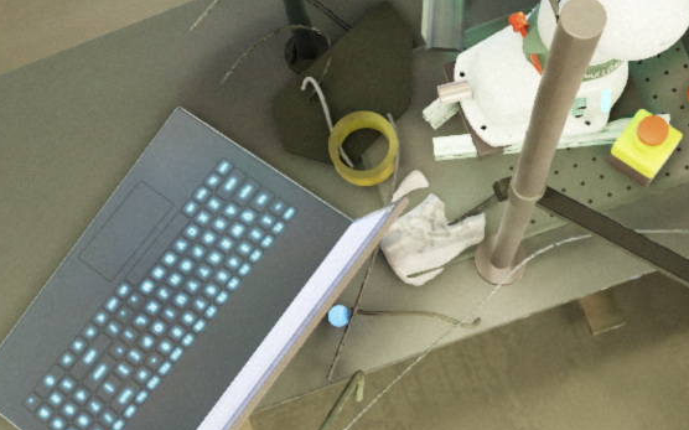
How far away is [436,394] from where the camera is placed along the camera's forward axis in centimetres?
215.6

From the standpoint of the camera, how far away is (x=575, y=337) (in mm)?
2152

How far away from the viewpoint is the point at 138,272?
1.368 m

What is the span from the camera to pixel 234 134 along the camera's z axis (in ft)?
4.705

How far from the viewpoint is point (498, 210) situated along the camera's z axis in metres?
1.353

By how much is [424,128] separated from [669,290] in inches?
39.06

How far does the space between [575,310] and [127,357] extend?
3.720 feet

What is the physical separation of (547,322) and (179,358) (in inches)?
41.55

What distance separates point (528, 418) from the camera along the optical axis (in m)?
2.124

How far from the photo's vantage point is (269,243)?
135.8 cm

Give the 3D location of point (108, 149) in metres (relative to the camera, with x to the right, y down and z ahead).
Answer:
(-0.341, -0.095, 1.451)

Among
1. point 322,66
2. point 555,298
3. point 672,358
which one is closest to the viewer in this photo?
point 555,298

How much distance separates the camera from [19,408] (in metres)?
1.342

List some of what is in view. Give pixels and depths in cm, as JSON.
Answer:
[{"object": "laptop", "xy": [104, 330], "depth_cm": 135.4}, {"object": "yellow stop switch", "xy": [646, 146], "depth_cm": 125.8}]

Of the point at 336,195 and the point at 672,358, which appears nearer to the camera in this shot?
the point at 336,195

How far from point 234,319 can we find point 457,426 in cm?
93.7

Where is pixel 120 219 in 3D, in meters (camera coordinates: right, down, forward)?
(-0.309, 0.007, 1.388)

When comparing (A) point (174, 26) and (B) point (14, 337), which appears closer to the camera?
(B) point (14, 337)
